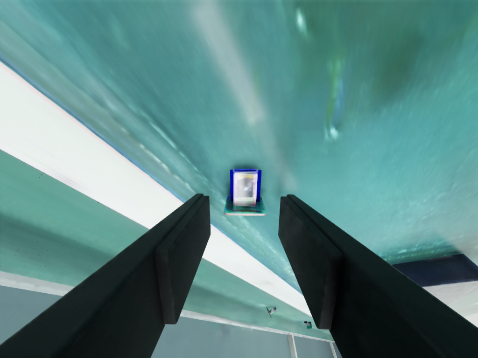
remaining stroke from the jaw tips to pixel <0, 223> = 43 millimeters
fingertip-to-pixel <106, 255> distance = 205 millimeters
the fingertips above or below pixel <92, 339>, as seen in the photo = Above
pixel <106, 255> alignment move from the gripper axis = Left by 167 millimeters, down by 92 millimeters
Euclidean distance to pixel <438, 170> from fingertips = 110 millimeters
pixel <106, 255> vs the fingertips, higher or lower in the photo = Lower
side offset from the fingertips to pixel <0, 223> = Left by 224 millimeters
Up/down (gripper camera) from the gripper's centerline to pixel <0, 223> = Down
